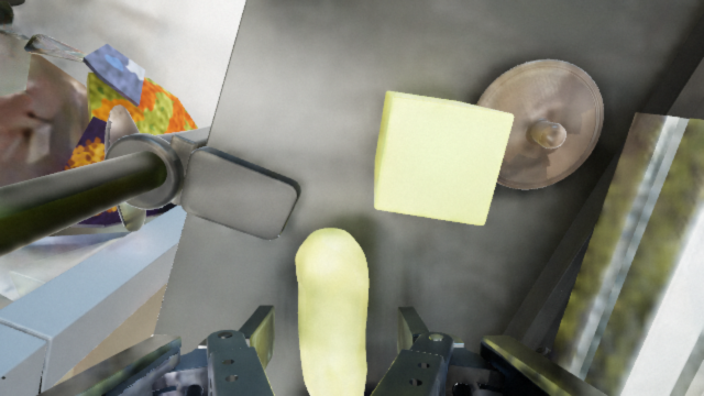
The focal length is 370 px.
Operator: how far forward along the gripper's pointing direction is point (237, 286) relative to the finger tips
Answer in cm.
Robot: 0.9 cm
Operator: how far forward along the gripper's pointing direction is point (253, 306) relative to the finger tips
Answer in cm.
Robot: 1.2 cm
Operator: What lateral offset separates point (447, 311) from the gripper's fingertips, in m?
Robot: 0.052 m to the right
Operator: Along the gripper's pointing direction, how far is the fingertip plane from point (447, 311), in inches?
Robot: 0.2 in
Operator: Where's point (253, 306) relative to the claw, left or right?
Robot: left
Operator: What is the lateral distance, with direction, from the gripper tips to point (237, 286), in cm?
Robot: 4.9 cm to the left
